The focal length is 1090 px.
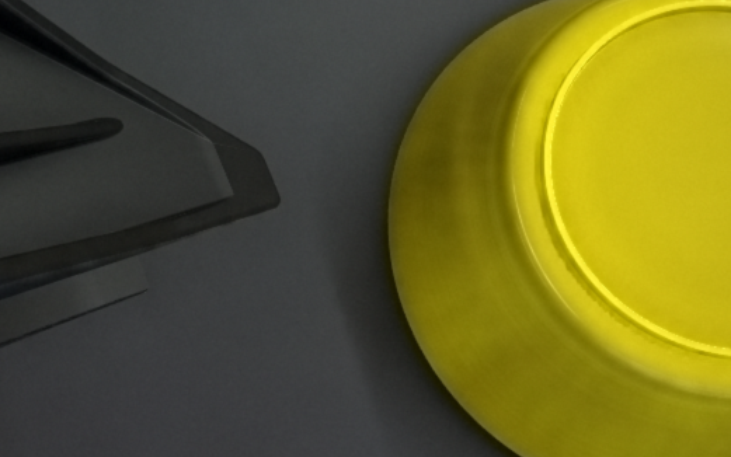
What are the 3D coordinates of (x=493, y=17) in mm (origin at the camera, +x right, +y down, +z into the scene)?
(45, -75, 391)

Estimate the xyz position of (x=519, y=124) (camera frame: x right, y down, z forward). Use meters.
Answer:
(0.043, -0.030, 0.312)

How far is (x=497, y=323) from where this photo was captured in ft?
1.059

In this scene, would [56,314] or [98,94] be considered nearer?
[98,94]

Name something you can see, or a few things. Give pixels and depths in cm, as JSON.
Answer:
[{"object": "yellow bowl", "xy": [573, 168], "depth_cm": 30.9}]

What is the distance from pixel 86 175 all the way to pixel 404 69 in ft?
0.667

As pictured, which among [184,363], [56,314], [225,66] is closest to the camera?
[56,314]

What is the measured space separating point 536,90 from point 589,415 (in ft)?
0.311

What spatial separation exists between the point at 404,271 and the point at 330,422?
0.054m

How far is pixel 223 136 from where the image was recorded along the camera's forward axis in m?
0.214

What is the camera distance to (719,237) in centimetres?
30.7

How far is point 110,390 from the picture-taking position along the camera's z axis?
0.342 metres

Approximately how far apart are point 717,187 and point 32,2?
0.752 feet

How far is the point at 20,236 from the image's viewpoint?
184 millimetres

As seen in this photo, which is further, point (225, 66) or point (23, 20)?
point (225, 66)

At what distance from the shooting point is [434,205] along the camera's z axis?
343 millimetres

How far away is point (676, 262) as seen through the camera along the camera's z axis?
0.304 meters

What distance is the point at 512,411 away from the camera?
340mm
